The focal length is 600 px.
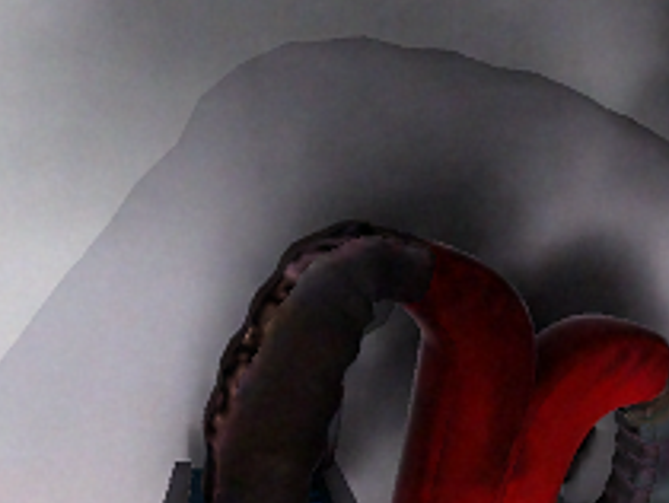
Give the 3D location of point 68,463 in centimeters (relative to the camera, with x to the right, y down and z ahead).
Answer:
(-5.6, 4.5, 11.2)

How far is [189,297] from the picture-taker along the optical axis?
4.46 inches

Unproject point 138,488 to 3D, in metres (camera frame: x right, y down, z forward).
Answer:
(-0.041, 0.050, 0.114)

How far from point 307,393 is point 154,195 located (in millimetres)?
50

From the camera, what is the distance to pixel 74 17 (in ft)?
0.35

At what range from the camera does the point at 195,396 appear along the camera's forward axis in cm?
11.4

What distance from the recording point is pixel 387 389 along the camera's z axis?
4.72 inches

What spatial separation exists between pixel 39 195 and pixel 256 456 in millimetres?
67

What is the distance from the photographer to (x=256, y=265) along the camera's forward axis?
0.376 ft

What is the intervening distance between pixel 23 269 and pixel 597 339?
4.44 inches

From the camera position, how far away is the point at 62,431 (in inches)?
4.38

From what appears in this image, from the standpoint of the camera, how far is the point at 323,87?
4.53 inches

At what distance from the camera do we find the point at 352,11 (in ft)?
0.38

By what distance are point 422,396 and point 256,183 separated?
5.1cm

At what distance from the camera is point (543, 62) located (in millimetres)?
125

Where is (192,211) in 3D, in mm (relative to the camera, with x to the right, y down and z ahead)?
(-27, -8, 113)

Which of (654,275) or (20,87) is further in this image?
(654,275)

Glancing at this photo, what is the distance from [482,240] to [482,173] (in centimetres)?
1.4

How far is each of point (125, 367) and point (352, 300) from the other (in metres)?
0.05
